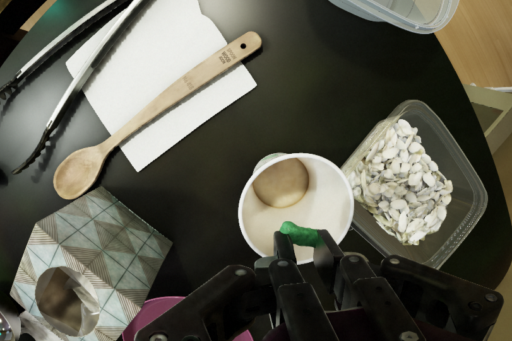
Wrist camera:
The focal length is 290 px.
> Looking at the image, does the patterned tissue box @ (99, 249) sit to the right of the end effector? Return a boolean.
False
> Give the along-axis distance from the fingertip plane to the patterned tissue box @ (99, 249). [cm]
5.6
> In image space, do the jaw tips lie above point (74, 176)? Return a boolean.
False
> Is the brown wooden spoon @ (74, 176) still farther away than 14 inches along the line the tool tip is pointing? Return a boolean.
False
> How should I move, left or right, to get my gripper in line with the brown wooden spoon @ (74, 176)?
left
